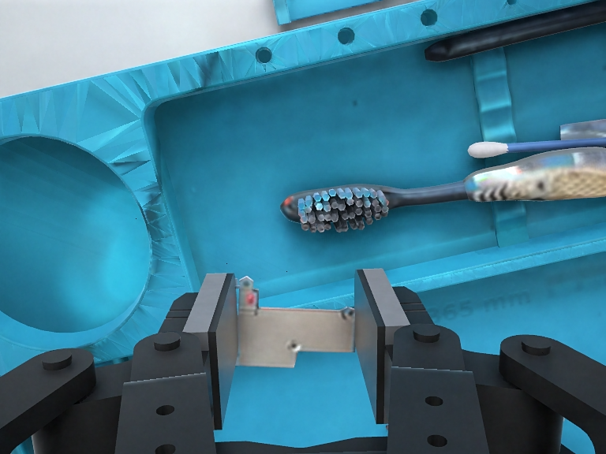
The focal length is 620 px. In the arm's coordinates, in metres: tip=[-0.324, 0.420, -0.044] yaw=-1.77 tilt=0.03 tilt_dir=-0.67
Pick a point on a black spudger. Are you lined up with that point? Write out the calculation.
Black spudger: at (469, 46)
Where the gripper would land: (291, 253)
Offset right in the picture ≈ 0.054 m
Offset up in the picture ≈ 0.065 m
Picture right, in the arm's axes = (cos(yaw), sin(yaw)) = (cos(-1.77), sin(-1.77)) = (-0.198, -0.980)
Picture up, in the arm's axes = (-sin(yaw), cos(yaw)) = (0.980, -0.198)
Move = offset right × picture right + offset up × picture up = 0.054 × (-0.198, -0.980) + 0.065 × (0.980, -0.198) = (0.053, -0.066) m
Target = tip + move = (-0.324, 0.420) + (0.053, -0.066) = (-0.271, 0.354) m
Distance to move = √(0.053² + (-0.066)²) = 0.085 m
Lined up (within 0.02 m)? 0.085 ≥ 0.02, so no
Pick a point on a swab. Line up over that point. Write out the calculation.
Swab: at (479, 148)
Where the gripper would land: (291, 253)
Offset right in the picture ≈ 0.060 m
Offset up in the picture ≈ 0.033 m
Picture right, in the arm's axes = (cos(yaw), sin(yaw)) = (cos(-1.77), sin(-1.77)) = (-0.198, -0.980)
Picture up, in the arm's axes = (-sin(yaw), cos(yaw)) = (0.980, -0.198)
Move = offset right × picture right + offset up × picture up = 0.060 × (-0.198, -0.980) + 0.033 × (0.980, -0.198) = (0.020, -0.065) m
Target = tip + move = (-0.324, 0.420) + (0.020, -0.065) = (-0.304, 0.355) m
Distance to move = √(0.020² + (-0.065)²) = 0.068 m
Already lined up (within 0.02 m)? 0.068 ≥ 0.02, so no
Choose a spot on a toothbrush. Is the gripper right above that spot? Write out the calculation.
Toothbrush: at (548, 173)
Where the gripper would land: (291, 253)
Offset right in the picture ≈ 0.079 m
Offset up in the picture ≈ 0.027 m
Picture right, in the arm's axes = (cos(yaw), sin(yaw)) = (cos(-1.77), sin(-1.77)) = (-0.198, -0.980)
Picture up, in the arm's axes = (-sin(yaw), cos(yaw)) = (0.980, -0.198)
Move = offset right × picture right + offset up × picture up = 0.079 × (-0.198, -0.980) + 0.027 × (0.980, -0.198) = (0.011, -0.083) m
Target = tip + move = (-0.324, 0.420) + (0.011, -0.083) = (-0.313, 0.337) m
Distance to move = √(0.011² + (-0.083)²) = 0.084 m
Lined up (within 0.02 m)? 0.084 ≥ 0.02, so no
